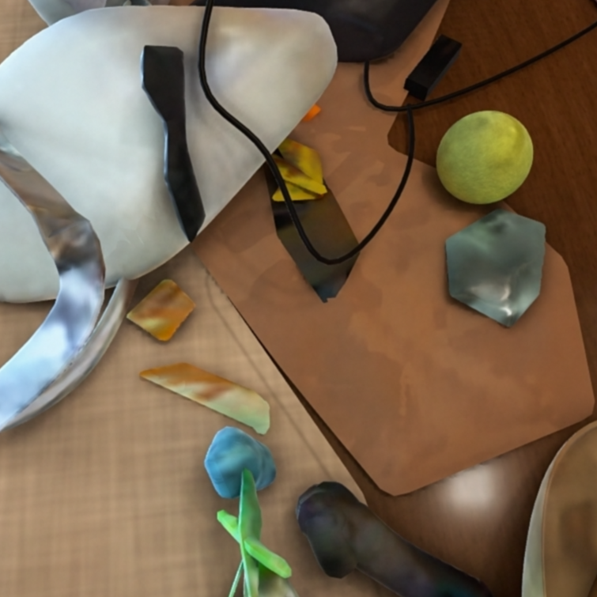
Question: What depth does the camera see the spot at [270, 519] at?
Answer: 364 mm

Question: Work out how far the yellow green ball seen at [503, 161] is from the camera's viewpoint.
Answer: 413 mm

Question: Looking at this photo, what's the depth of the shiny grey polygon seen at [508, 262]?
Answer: 425 mm

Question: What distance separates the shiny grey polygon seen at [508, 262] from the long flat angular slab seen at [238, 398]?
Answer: 200 mm

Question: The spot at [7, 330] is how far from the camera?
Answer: 414 mm

